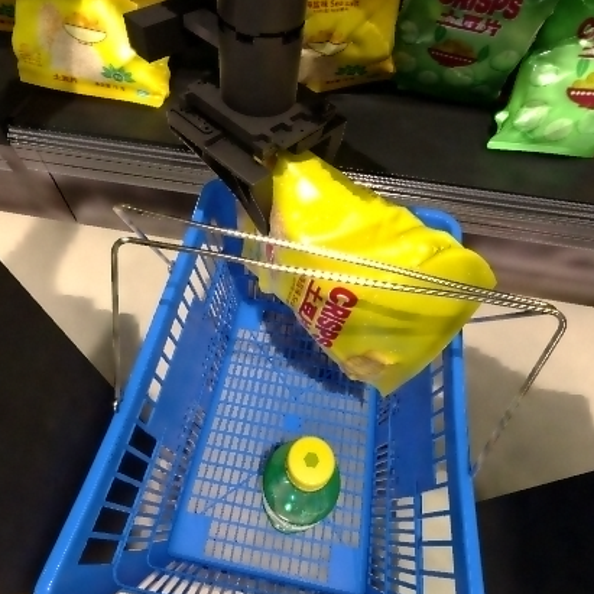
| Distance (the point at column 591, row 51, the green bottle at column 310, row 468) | 50 centimetres. |
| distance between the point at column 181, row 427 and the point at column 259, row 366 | 14 centimetres. |
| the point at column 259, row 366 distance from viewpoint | 54 centimetres. |
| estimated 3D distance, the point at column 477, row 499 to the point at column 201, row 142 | 47 centimetres. |
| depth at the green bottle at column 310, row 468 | 26 centimetres. |
